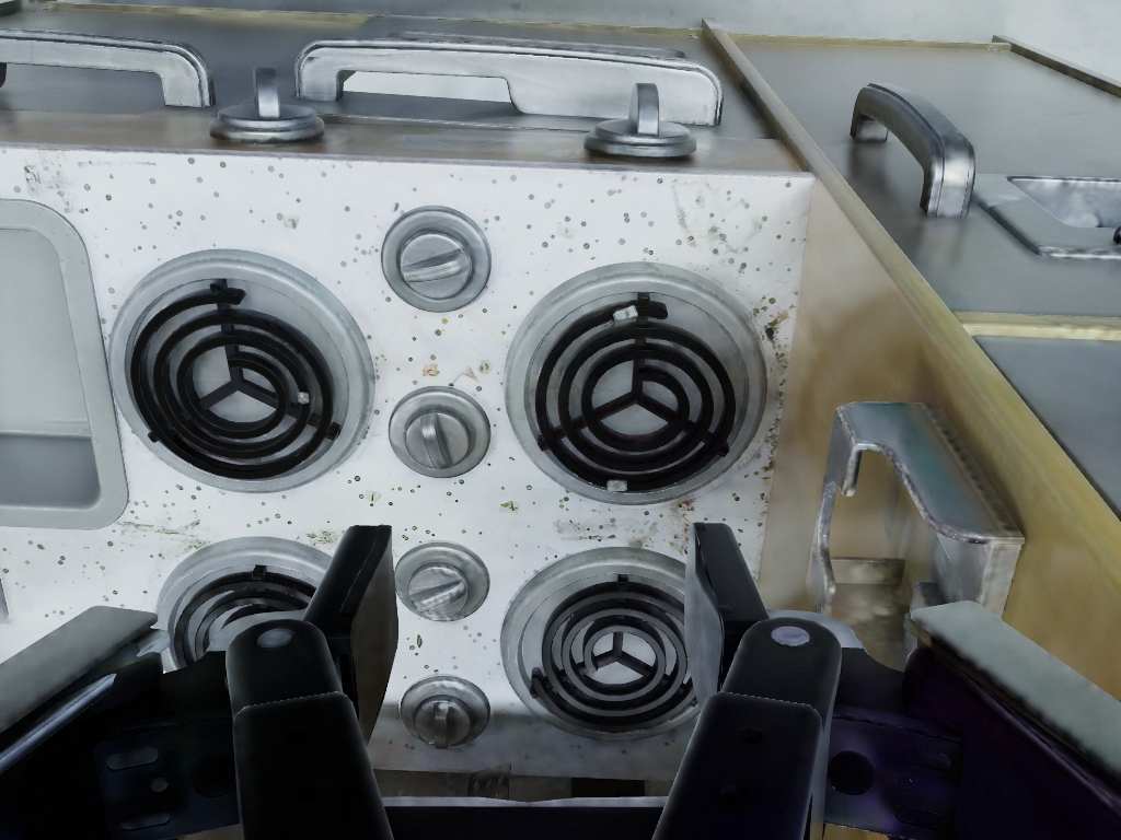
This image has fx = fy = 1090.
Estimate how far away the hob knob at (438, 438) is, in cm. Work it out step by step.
True size ≈ 3.4 cm
Opposite edges: (409, 424), (467, 453)
Size in the image = √((467 - 409)² + (453 - 424)²) = 65 px
Depth = focal length × true size / size in the image = 1090 × 3.4 / 65 = 57.0 cm
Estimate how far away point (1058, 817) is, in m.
0.105
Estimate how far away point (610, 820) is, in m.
0.101
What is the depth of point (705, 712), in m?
0.107
